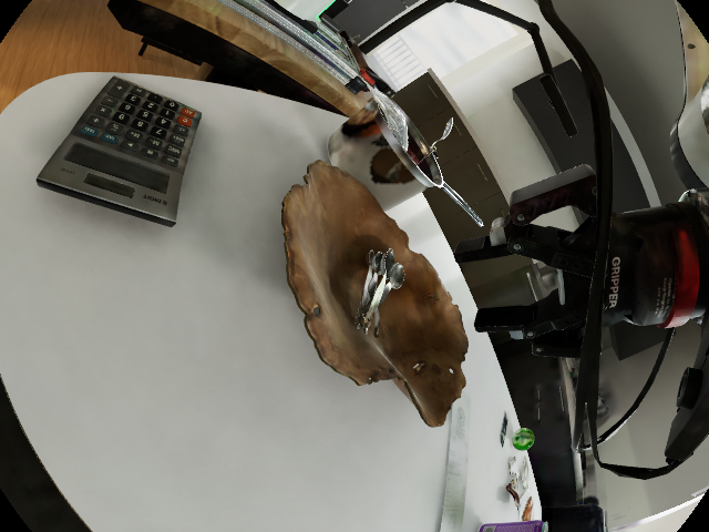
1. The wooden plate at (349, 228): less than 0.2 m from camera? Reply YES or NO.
NO
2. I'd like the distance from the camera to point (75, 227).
0.122 m
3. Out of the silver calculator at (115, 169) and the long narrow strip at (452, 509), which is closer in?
the silver calculator
